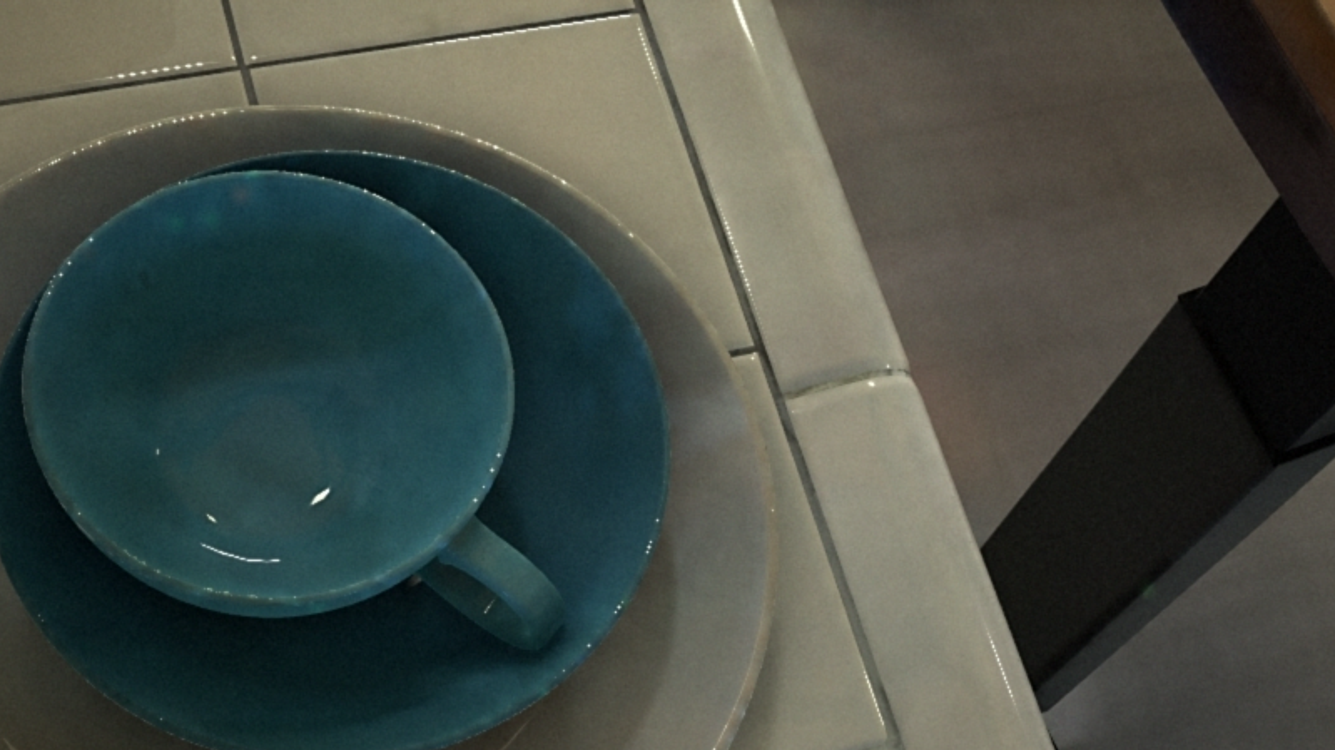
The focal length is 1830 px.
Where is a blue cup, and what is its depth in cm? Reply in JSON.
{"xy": [243, 388], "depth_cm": 43.3}
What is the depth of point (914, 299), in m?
1.582
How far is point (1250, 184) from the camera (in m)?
1.697
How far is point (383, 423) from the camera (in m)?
0.435
